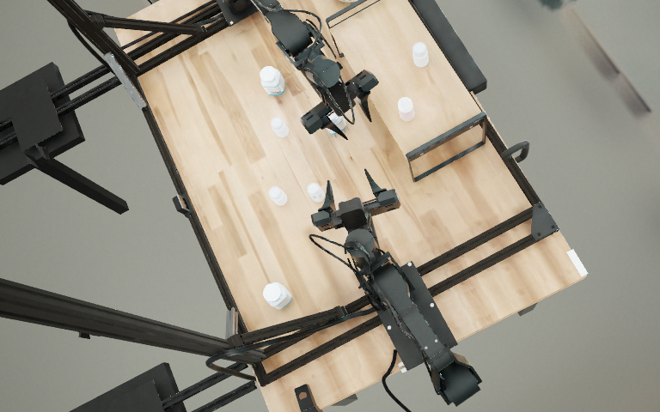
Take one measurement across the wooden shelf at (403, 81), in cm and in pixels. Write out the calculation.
Physical span ≈ 19.6 cm
Opposite edges: (371, 101), (445, 57)
Span in pixels = √((445 - 371)² + (101 - 57)²) = 86 px
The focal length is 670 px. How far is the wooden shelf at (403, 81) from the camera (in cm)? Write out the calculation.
Depth = focal length · physical span / span in pixels = 670 · 19.6 / 86 = 152.7 cm
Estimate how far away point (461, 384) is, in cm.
130.3
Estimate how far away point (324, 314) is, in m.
1.50
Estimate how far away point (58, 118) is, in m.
1.88
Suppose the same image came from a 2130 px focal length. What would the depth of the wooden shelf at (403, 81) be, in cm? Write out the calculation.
Depth = focal length · physical span / span in pixels = 2130 · 19.6 / 86 = 485.4 cm
